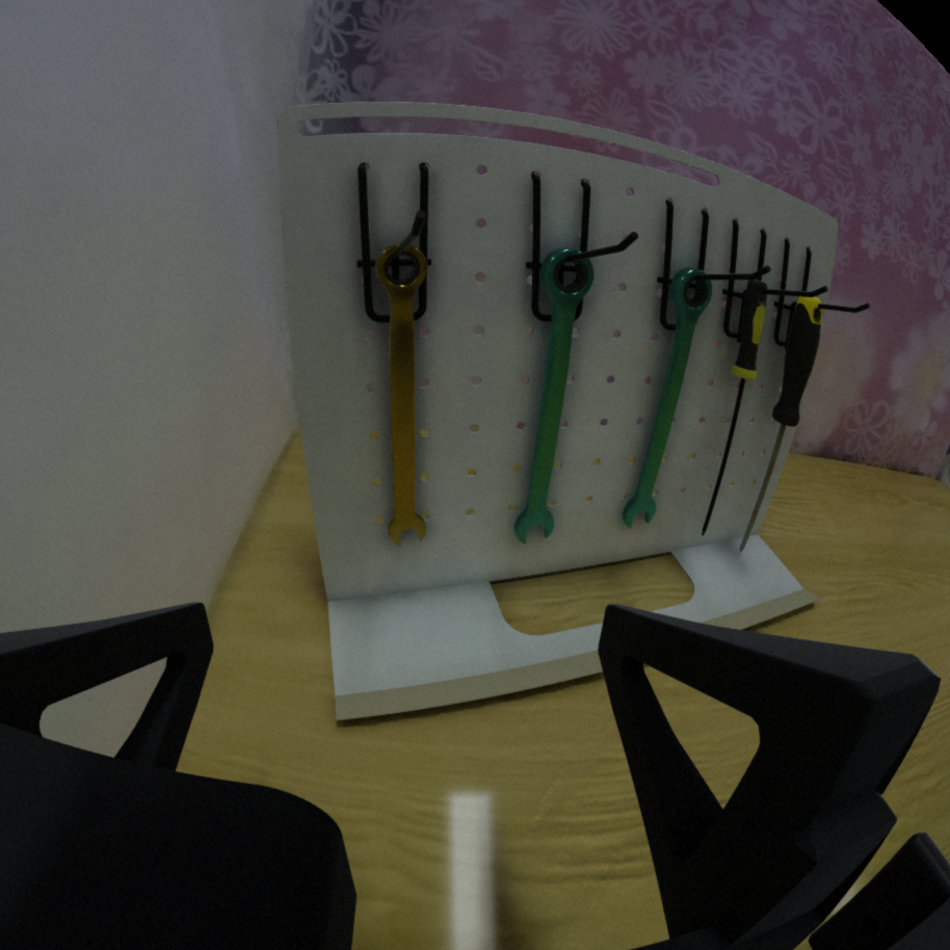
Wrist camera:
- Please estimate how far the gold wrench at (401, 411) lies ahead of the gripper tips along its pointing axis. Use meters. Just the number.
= 0.129
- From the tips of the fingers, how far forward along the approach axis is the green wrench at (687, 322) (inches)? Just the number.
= 5.5
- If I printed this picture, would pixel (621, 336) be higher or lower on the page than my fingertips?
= Higher.
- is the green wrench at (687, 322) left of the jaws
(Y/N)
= N.
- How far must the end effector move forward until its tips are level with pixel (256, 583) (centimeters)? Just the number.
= 17.4
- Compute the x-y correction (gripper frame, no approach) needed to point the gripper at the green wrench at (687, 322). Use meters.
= right: 0.146; up: 0.091
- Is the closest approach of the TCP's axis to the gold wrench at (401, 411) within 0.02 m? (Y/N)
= N.
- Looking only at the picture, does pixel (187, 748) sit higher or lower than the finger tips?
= Lower.
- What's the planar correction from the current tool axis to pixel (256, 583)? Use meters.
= left: 0.106; down: 0.078
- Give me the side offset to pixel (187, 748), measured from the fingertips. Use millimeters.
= left: 118
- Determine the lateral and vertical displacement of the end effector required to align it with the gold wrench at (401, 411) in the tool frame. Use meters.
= left: 0.005; up: 0.038
